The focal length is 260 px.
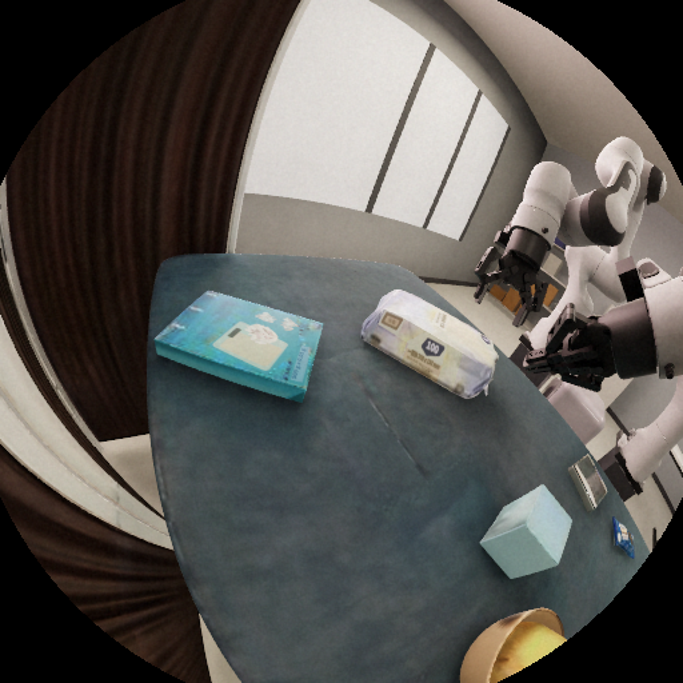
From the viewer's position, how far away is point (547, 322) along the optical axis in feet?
2.039

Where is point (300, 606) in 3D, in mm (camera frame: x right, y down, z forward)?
(-31, 204, 122)

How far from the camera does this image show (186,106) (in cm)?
26.6

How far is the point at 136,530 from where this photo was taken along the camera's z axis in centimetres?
21.2

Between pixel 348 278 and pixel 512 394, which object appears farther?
pixel 348 278

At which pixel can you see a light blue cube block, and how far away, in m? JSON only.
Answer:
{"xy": [542, 524], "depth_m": 0.153}

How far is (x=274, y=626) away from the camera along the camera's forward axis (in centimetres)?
10.2

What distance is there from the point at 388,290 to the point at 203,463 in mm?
540

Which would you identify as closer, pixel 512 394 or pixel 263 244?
pixel 512 394

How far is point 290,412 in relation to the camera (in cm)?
27.0

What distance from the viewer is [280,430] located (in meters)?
0.250

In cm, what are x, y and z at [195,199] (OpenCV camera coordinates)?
(-29.5, -28.7, 40.9)

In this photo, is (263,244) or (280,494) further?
(263,244)

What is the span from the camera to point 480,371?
0.359m

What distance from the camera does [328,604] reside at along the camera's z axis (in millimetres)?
127

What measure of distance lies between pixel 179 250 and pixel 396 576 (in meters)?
0.646

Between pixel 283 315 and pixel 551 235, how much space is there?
47.0 centimetres

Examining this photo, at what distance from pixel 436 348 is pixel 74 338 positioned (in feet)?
2.672

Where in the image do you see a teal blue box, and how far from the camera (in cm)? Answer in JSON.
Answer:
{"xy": [263, 338], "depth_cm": 31.0}
